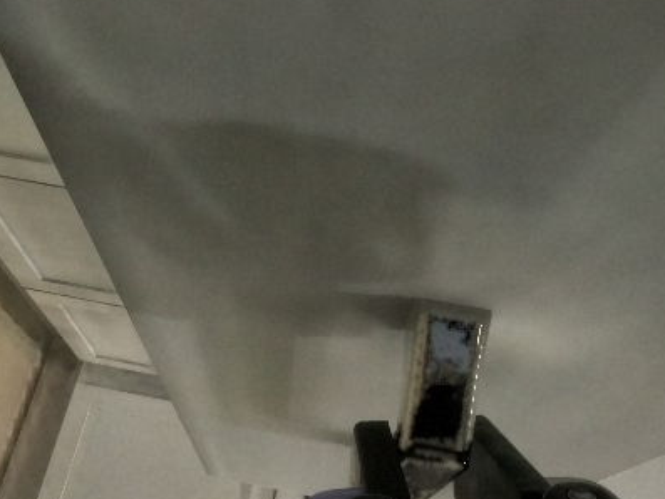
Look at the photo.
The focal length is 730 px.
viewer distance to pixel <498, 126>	10 centimeters
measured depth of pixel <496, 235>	12 centimeters
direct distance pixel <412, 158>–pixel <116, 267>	9 centimeters
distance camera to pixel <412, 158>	11 centimeters
